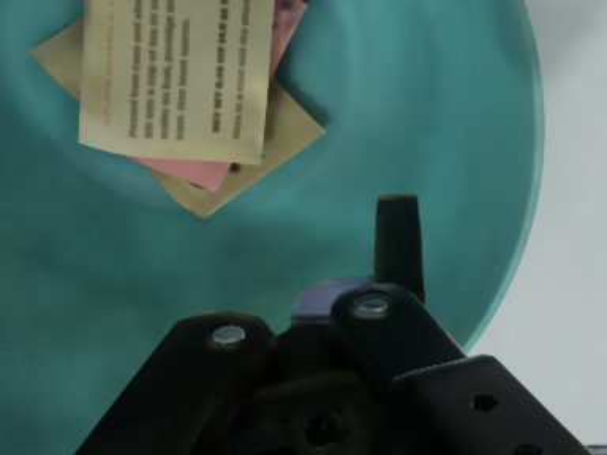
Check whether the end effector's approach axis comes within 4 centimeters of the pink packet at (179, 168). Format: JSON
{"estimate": false}
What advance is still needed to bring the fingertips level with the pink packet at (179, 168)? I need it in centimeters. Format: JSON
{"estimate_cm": 7.9}
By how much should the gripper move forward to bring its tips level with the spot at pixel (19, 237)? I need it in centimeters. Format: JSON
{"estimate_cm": 7.9}
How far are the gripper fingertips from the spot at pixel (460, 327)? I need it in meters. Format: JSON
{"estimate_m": 0.051}
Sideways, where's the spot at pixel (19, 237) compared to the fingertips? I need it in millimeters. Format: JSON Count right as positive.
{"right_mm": -133}
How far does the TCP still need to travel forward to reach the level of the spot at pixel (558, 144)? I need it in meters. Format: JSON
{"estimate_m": 0.103}
